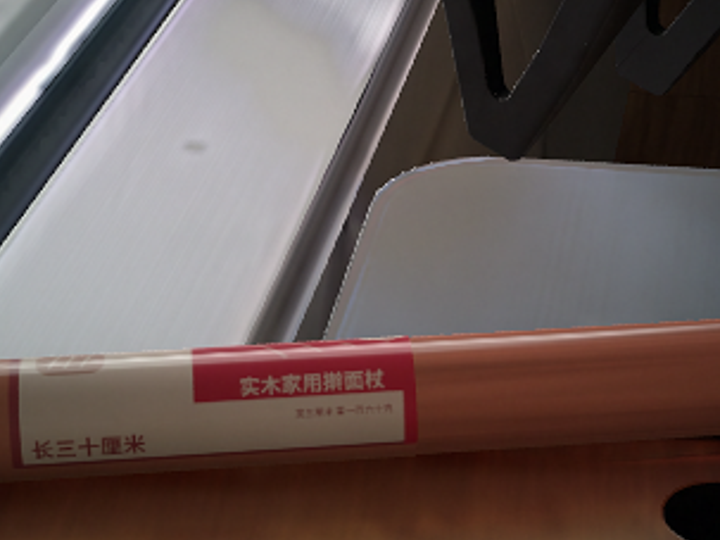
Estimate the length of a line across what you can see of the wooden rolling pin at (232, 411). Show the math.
Real span: about 3.1 cm
Edge pixels: (229, 347), (236, 465)
Span in pixels = sqrt((236 - 229)^2 + (465 - 347)^2) = 118 px
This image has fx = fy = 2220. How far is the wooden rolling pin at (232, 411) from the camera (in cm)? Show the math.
Distance from the camera = focal length * real span / span in pixels = 2220 * 3.1 / 118 = 58.3 cm
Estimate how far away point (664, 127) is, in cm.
249.4
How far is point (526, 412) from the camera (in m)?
0.58
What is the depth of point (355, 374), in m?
0.57
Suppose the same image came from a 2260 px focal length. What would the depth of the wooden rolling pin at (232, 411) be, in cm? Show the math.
Distance from the camera = focal length * real span / span in pixels = 2260 * 3.1 / 118 = 59.4 cm
